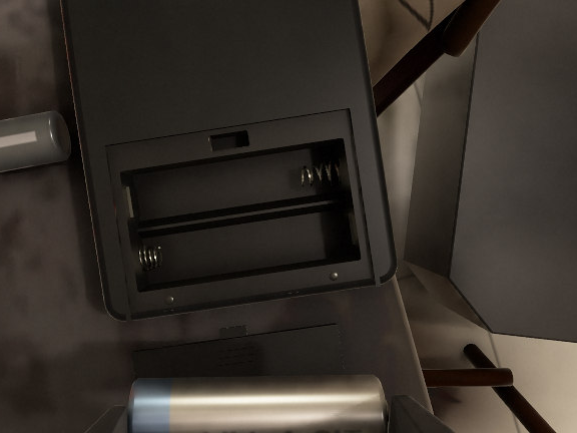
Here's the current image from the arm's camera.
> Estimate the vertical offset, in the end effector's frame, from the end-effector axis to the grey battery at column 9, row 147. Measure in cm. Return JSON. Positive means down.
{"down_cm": -3.6}
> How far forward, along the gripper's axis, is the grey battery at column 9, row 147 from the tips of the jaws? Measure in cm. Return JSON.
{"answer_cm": 6.4}
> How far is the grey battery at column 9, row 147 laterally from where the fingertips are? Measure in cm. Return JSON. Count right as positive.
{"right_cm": -6.6}
